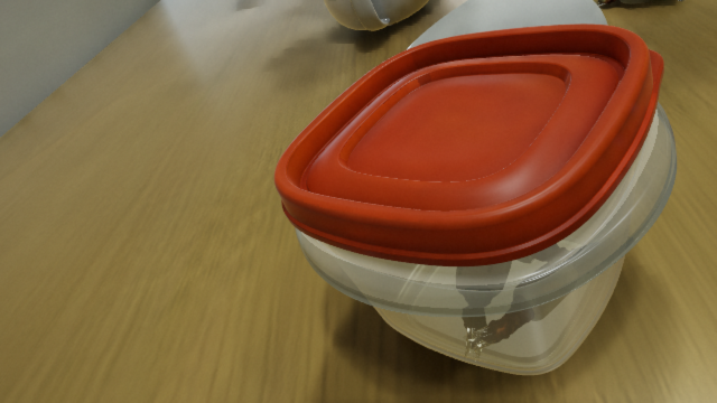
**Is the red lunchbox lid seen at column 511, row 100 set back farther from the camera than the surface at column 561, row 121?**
Yes.

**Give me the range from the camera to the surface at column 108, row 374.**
It's about 0.273 metres away.

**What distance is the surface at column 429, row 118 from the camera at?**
The camera is 0.193 metres from the surface at column 429, row 118.

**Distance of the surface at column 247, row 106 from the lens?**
I'd estimate 0.511 metres.

